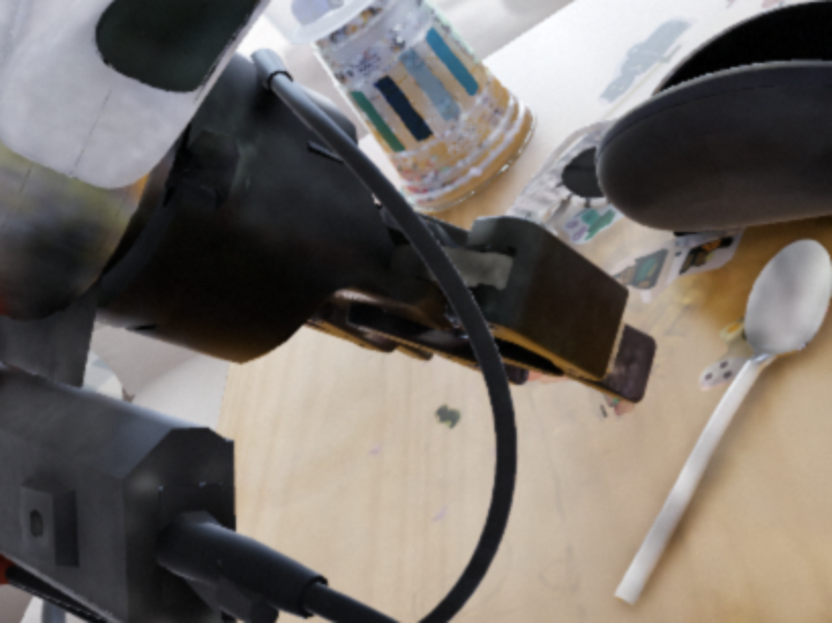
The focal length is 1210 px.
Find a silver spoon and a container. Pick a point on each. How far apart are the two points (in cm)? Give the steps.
Silver spoon: at (786, 298), depth: about 47.9 cm
Container: at (444, 141), depth: about 69.0 cm
Gap in the image plane: about 17.9 cm
Depth gap = 69.0 - 47.9 = 21.1 cm
Total distance = sqrt(gap in the image plane^2 + depth gap^2) = sqrt(17.9^2 + 21.1^2) = 27.7 cm
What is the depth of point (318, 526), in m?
0.578
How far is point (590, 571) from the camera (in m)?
0.453
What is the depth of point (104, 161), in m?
0.245
